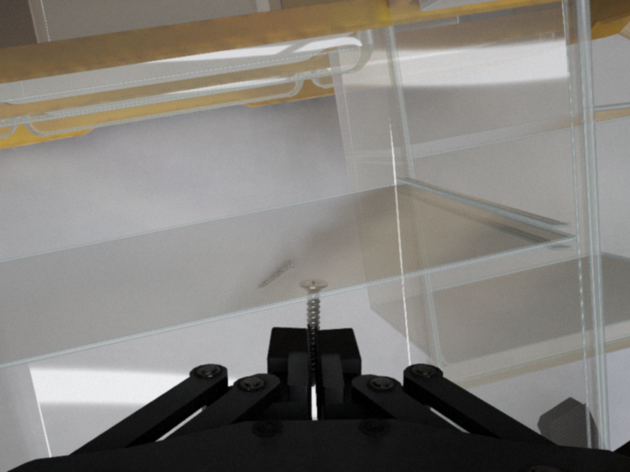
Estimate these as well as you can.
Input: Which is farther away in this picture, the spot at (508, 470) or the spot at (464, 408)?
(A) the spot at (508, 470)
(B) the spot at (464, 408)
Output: B
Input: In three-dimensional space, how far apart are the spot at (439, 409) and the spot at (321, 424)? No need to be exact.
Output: 3cm
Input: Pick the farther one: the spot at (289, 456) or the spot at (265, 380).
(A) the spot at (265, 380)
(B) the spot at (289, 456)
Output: A
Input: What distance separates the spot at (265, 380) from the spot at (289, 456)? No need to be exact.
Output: 3cm
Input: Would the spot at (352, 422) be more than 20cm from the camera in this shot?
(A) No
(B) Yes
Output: A
